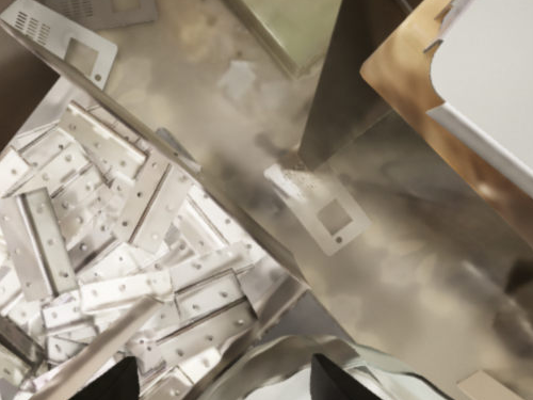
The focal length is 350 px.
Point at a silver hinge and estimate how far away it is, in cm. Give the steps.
Location: (35, 229)
Edges: (18, 194), (52, 296)
Size in pixels = sqrt((52 - 18)^2 + (296 - 194)^2) = 108 px
Real size ≈ 7.1 cm
Depth = focal length * real size / size in pixels = 350 * 7.1 / 108 = 23.0 cm
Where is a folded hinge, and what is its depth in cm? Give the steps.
Location: (108, 140)
Edges: (64, 112), (141, 168)
Size in pixels = sqrt((141 - 64)^2 + (168 - 112)^2) = 95 px
Real size ≈ 7.2 cm
Depth = focal length * real size / size in pixels = 350 * 7.2 / 95 = 26.5 cm
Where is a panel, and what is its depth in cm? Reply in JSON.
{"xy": [47, 15], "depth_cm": 84.6}
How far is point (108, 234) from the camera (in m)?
0.267
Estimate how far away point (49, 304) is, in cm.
29.1
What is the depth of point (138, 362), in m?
0.302
